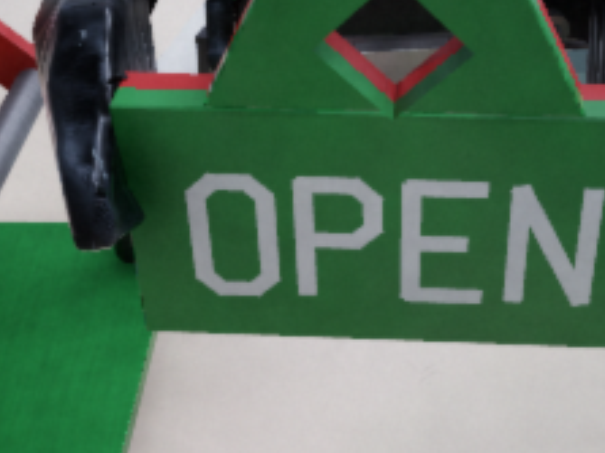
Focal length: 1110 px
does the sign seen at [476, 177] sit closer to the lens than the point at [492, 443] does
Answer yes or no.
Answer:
Yes
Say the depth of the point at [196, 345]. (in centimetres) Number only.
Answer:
47.2
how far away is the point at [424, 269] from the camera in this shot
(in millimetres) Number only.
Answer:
140
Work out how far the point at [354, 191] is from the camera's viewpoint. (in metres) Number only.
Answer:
0.134
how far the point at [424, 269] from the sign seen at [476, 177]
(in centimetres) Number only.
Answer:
1.6
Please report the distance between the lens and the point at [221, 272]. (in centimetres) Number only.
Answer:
14.4
